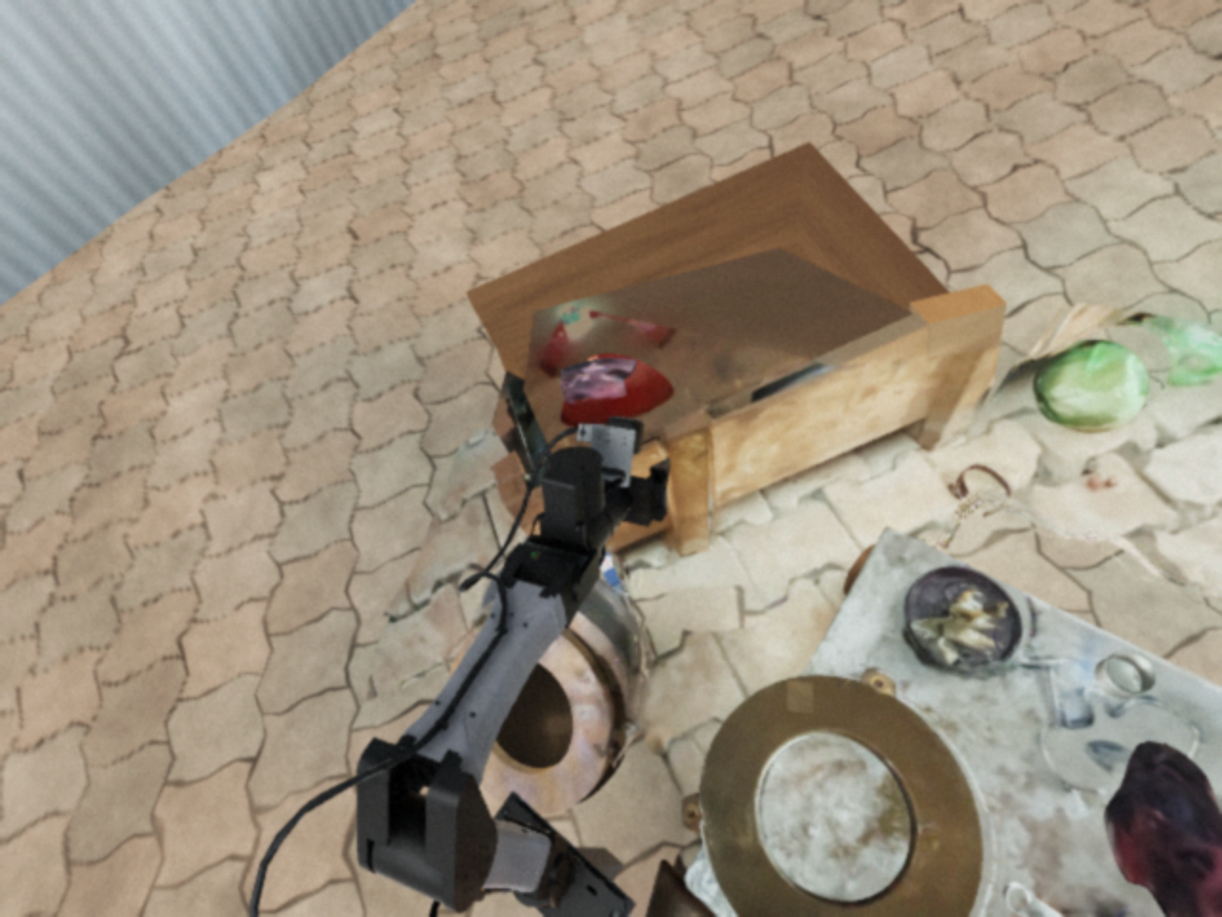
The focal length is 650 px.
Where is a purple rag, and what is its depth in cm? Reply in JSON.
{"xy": [608, 369], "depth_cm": 107.4}
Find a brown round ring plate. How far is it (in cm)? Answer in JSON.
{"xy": [726, 810], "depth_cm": 81.3}
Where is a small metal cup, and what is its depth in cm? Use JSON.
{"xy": [1127, 677], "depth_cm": 81.2}
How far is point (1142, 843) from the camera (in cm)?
71.2
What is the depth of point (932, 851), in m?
0.749
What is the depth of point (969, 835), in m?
0.749
